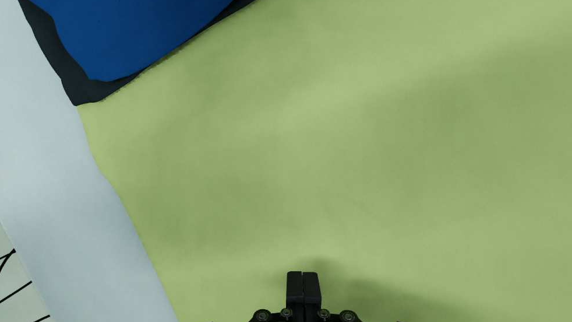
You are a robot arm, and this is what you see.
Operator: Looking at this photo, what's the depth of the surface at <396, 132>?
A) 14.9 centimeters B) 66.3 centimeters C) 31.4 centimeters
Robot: A
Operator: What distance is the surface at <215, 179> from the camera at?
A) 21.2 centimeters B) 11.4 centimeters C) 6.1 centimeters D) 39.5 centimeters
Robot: A
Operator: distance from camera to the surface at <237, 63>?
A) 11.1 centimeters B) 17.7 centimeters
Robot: B
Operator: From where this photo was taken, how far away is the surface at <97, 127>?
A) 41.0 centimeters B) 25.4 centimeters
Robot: B
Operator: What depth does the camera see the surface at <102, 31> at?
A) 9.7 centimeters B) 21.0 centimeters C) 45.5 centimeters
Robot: B
